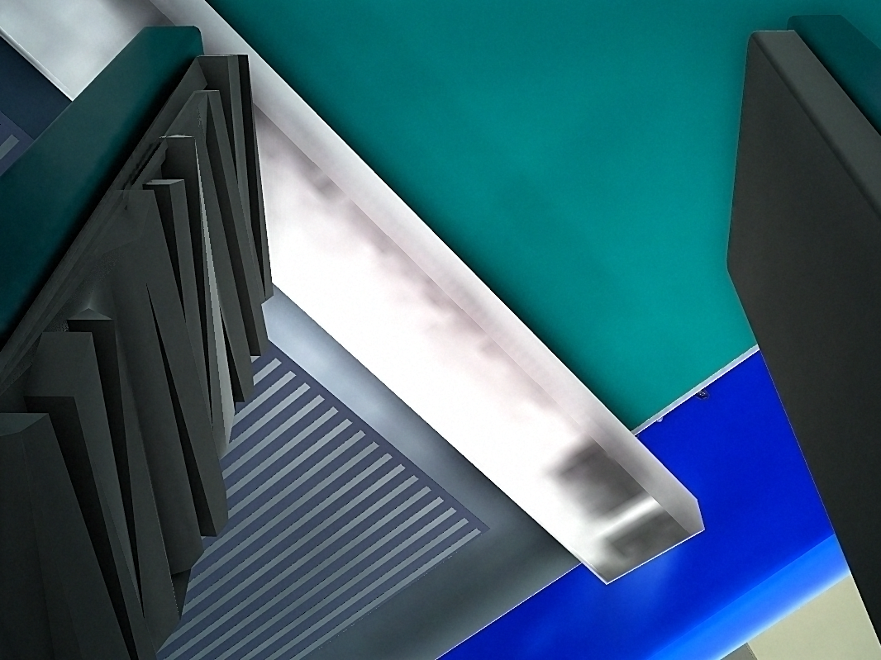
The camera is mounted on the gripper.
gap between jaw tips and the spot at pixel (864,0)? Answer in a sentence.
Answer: From the fingertips, the distance to the spot at pixel (864,0) comes to 1.7 inches.
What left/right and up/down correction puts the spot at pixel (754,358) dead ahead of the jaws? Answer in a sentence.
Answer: Pointing the fingers straight at the spot at pixel (754,358) calls for a shift of 3.3 inches right and 6.5 inches down.
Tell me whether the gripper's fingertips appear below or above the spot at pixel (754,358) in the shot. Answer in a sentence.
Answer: In the shot, the gripper's fingertips are above the spot at pixel (754,358).
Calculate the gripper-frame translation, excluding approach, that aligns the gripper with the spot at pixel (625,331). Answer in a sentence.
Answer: In the plane perpendicular to the gripper's axis, the tool must move to align with the spot at pixel (625,331) by 0.5 inches right and 1.2 inches down.
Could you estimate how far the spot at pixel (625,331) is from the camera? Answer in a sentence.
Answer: Measured from the camera, the spot at pixel (625,331) is 4.8 inches away.
